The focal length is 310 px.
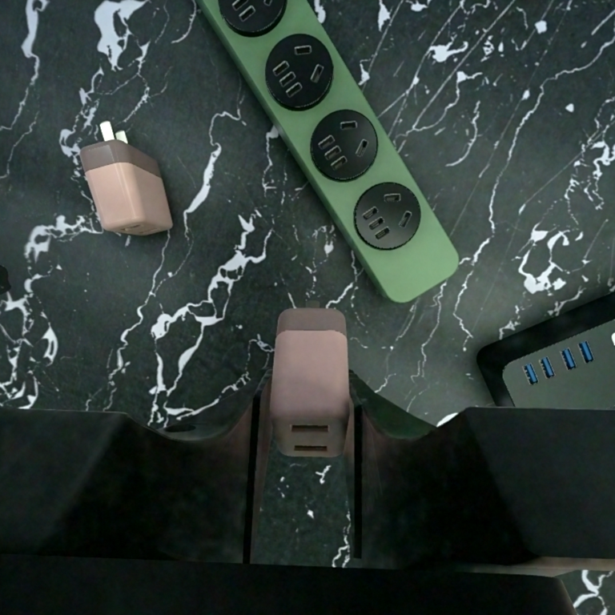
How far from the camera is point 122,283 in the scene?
219 mm

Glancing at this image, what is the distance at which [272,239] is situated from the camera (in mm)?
207

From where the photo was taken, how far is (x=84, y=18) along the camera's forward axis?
0.196 metres

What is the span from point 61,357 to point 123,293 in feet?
0.236

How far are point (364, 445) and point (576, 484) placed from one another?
6.7cm

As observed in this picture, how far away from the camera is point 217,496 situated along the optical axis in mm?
65

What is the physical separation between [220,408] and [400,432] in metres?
0.049

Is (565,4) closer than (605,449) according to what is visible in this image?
No

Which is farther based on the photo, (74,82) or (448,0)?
(74,82)

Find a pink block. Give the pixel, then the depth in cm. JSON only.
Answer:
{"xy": [120, 207], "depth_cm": 17.0}

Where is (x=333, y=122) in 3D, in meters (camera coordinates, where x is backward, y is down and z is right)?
(-0.165, -0.099, 0.014)

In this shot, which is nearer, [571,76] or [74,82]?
[571,76]

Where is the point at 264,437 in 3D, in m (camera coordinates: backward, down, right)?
(-0.113, 0.047, -0.016)

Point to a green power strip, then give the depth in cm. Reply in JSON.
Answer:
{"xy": [423, 256], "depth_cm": 17.4}

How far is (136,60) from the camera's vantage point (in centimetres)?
19.8

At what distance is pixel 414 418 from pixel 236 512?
2.14 inches

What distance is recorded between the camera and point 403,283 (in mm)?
177

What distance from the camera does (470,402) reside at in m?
0.212

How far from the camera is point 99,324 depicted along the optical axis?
22.5 cm

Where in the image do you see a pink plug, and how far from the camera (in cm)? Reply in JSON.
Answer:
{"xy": [300, 352], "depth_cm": 10.7}
